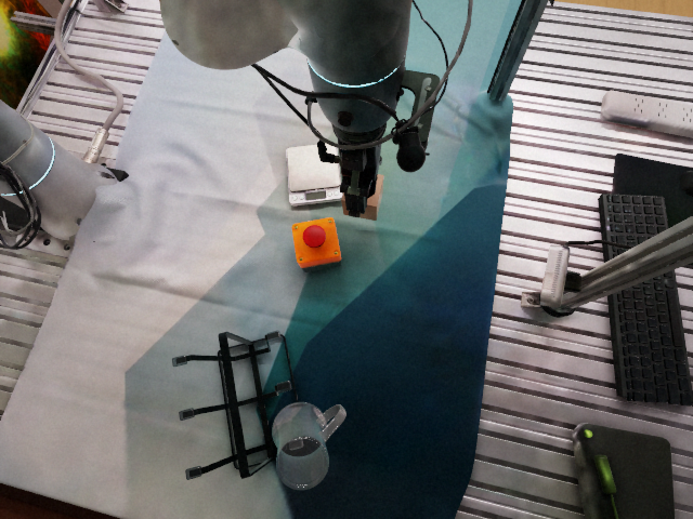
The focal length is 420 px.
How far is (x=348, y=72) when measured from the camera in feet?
1.207

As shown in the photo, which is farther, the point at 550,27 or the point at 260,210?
the point at 550,27

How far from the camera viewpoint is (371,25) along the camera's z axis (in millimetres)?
322

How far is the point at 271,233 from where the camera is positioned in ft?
2.676

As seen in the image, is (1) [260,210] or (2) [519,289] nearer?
(2) [519,289]

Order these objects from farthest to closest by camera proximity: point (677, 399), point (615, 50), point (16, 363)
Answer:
1. point (615, 50)
2. point (16, 363)
3. point (677, 399)

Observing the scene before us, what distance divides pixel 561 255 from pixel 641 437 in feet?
1.097

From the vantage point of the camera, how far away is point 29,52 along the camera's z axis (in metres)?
1.283

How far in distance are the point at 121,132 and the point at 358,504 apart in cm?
87.4

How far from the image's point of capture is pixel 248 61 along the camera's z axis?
379mm

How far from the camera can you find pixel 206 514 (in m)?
0.677

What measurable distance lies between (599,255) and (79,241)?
38.27 inches

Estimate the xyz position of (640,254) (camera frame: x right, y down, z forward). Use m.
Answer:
(0.342, -0.006, 0.484)

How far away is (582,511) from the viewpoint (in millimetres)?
659

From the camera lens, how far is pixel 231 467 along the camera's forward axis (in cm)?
69.5

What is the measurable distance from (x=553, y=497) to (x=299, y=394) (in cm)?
43.8

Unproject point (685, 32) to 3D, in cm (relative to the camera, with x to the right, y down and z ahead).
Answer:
(73.4, -49.0, 90.0)
